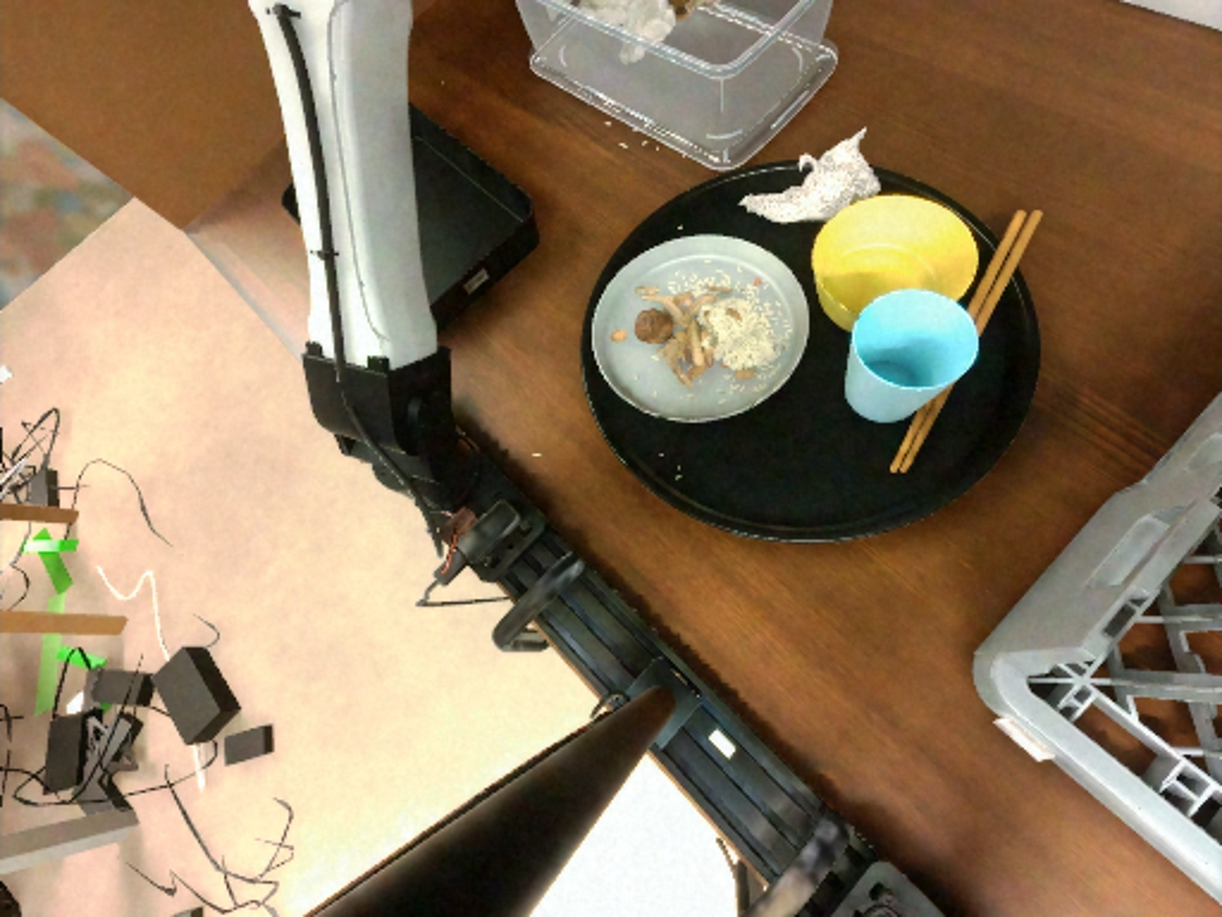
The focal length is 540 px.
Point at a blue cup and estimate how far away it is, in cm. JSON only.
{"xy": [891, 376], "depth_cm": 44.0}
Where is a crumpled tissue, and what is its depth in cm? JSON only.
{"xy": [843, 189], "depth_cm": 48.9}
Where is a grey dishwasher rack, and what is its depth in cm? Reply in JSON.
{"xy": [1189, 509], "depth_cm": 28.8}
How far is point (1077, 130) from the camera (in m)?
0.489
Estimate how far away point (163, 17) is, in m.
0.554
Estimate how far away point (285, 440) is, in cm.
147.5
